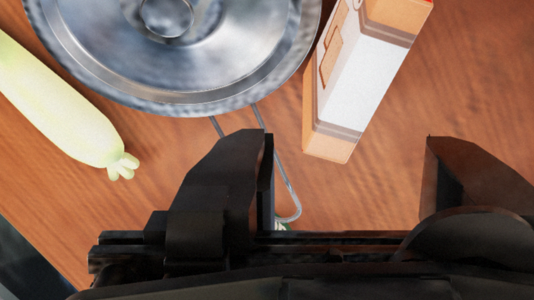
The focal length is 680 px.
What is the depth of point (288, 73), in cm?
24.7
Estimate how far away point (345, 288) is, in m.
0.107
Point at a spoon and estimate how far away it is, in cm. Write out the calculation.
Pixel: (68, 115)
Endpoints: (34, 125), (69, 85)
Size in pixels = sqrt((69 - 34)^2 + (125 - 85)^2) = 53 px
Actual size: about 2.1 cm
Depth = focal length * actual size / size in pixels = 680 * 2.1 / 53 = 26.9 cm
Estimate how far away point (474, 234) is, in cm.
11.7
